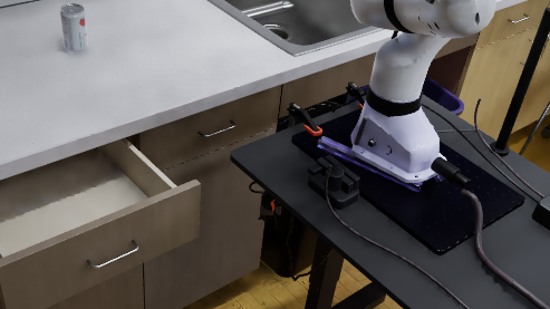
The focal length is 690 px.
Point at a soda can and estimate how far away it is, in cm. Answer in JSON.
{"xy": [78, 31], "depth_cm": 165.0}
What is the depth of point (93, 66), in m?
1.65
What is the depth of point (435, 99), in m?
2.56
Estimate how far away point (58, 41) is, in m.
1.72
